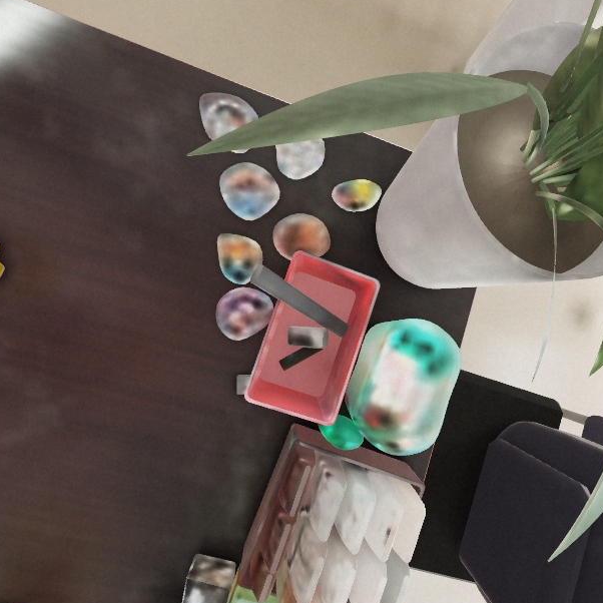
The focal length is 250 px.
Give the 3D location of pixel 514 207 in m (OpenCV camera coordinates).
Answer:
(0.144, -0.062, 0.168)

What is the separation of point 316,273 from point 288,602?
0.30 metres

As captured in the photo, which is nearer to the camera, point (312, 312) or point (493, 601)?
point (312, 312)

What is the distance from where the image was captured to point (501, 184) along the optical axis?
0.17 metres

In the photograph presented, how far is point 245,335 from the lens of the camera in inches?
10.90

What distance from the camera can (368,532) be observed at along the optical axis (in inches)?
8.63

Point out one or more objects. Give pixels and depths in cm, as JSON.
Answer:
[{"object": "small glossy block", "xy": [207, 574], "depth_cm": 24.1}, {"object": "potted plant", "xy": [540, 108], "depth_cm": 12.0}, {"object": "dark grey bar", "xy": [324, 319], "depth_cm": 25.0}, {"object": "reddish-brown tray", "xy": [371, 456], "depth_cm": 26.2}]

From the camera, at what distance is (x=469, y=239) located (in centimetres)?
15.7

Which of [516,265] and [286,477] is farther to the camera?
[286,477]

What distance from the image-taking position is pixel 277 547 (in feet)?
0.70

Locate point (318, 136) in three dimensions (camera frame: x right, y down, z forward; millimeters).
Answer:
(5, -52, 82)

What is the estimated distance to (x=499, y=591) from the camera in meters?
0.37

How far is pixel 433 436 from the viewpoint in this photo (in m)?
0.23

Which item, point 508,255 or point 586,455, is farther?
point 586,455

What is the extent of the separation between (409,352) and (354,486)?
13.3 centimetres

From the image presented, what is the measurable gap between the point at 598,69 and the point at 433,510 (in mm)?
705

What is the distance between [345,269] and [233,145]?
165mm

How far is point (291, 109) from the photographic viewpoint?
3.75 inches
